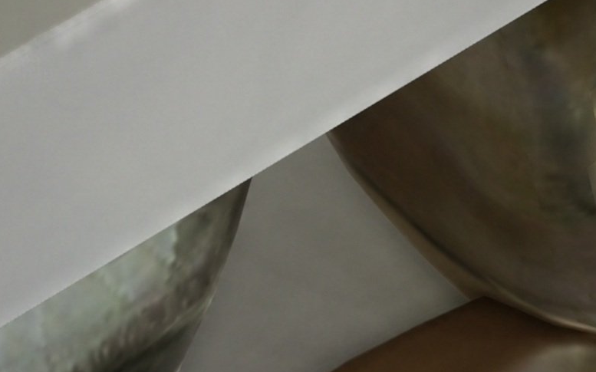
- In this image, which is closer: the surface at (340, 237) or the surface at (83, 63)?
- The surface at (83, 63)
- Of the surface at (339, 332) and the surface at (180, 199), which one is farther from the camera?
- The surface at (339, 332)
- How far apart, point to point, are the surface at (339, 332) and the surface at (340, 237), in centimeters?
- 2.2 centimetres
